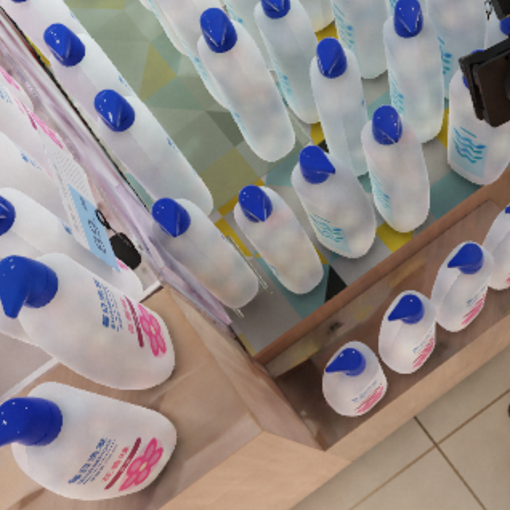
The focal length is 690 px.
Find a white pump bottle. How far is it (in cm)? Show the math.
Position in the image: (183, 220)
Edges: (184, 269), (221, 232)
Apparent size = sqrt((221 - 184)^2 + (269 - 232)^2) = 52 px
Physical size: about 6.0 cm
Distance from the camera = focal length * physical size / apparent size = 690 * 6.0 / 52 = 79.6 cm
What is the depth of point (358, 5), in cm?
90.3
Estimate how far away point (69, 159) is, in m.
0.709
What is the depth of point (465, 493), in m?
1.434
